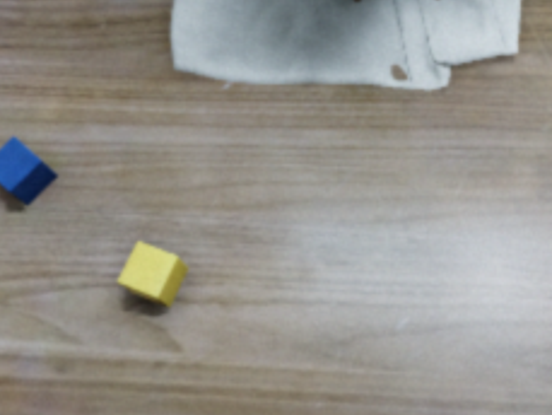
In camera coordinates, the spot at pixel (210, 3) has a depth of 53.0 cm.
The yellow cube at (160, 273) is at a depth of 45.6 cm.
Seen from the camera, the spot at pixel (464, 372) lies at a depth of 43.7 cm.
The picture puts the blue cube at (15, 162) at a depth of 49.2 cm.
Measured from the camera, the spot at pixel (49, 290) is 49.0 cm away.
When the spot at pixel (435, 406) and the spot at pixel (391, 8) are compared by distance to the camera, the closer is the spot at pixel (435, 406).
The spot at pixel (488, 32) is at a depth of 49.3 cm.
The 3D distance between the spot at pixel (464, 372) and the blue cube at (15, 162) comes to 27.8 cm.
